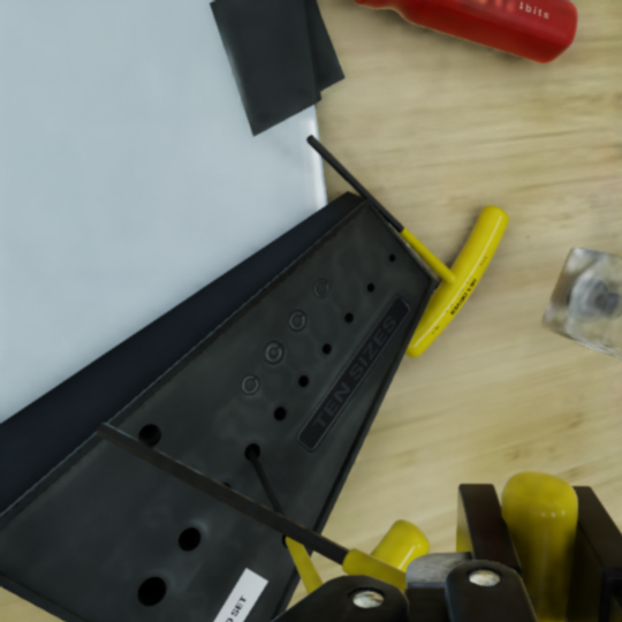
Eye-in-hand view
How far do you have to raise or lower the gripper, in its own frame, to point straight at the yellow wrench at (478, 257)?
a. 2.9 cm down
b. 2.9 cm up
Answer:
b. 2.9 cm up
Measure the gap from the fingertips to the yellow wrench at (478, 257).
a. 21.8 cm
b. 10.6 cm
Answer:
a. 21.8 cm
